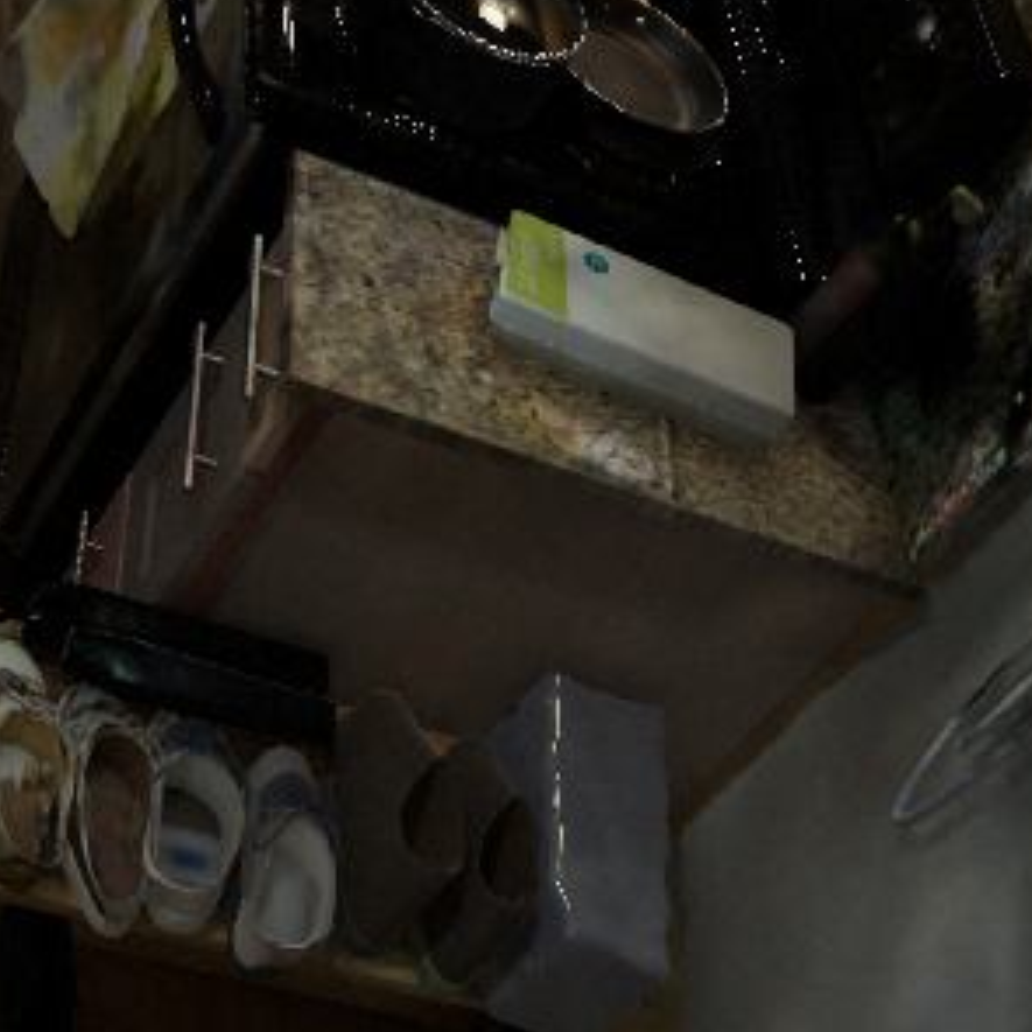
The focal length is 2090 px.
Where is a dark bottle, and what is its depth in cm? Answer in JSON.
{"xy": [872, 323], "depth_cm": 188.6}
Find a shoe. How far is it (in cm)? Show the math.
Location: (99, 767)
Edges: (109, 696), (115, 936)
Apparent size = √((115 - 109)² + (936 - 696)²) = 240 px
Physical size ≈ 20.0 cm
Distance = focal length · physical size / apparent size = 2090 · 20.0 / 240 = 174.2 cm
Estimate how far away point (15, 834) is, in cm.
168.5
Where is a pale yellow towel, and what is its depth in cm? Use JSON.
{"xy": [99, 57], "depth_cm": 204.1}
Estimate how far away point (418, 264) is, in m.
1.814
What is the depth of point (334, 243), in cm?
177.7
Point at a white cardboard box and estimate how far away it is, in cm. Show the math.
Location: (550, 278)
Edges: (497, 272), (794, 400)
Apparent size = √((794 - 497)² + (400 - 272)²) = 323 px
Physical size ≈ 28.7 cm
Distance = focal length · physical size / apparent size = 2090 · 28.7 / 323 = 185.7 cm
